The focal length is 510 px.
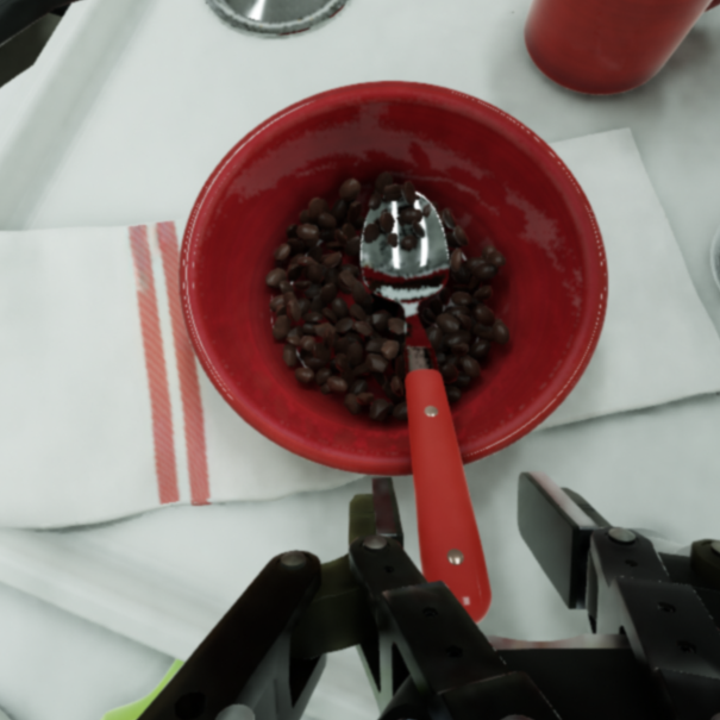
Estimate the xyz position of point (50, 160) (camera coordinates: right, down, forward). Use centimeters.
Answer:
(-17.2, -11.0, 27.0)

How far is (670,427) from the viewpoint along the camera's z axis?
243mm

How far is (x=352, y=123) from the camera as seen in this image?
0.225 m

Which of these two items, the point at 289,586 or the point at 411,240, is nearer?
the point at 289,586

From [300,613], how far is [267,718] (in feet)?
0.059

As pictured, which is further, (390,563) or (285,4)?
(285,4)

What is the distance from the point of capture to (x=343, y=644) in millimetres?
109

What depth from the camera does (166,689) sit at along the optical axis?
0.076 meters

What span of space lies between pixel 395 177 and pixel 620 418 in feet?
0.509

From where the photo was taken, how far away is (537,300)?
22.4 centimetres

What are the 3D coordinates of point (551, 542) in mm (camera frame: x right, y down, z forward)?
(50, 48, 137)

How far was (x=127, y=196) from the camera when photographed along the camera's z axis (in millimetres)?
270

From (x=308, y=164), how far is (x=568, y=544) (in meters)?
0.187

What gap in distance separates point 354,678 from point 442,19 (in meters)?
0.346

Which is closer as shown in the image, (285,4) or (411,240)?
(411,240)

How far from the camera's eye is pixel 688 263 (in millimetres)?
265

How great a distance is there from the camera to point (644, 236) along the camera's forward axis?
263 millimetres
